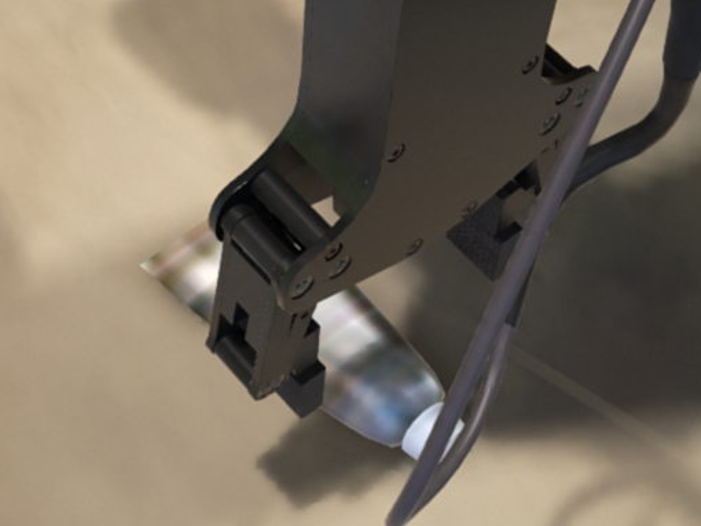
is the surface at column 221, row 338 more distant from the lens than the surface at column 579, row 150
Answer in JSON. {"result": true}
What's the depth to the surface at column 210, row 275 (cm)? Answer in JSON. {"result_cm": 45.1}
Which is at less depth: the surface at column 436, row 376 or the surface at column 665, row 67? Answer in JSON. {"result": "surface at column 665, row 67"}
From this vantage point, how far off is the surface at column 565, row 80 (cm)? Answer in JSON. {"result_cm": 34.6}
